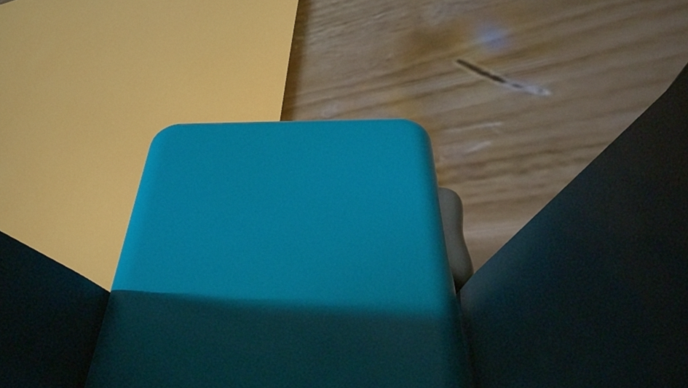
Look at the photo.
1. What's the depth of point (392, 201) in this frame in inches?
About 4.2 in
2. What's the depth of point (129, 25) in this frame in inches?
About 13.7 in
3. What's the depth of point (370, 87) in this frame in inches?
About 9.7 in
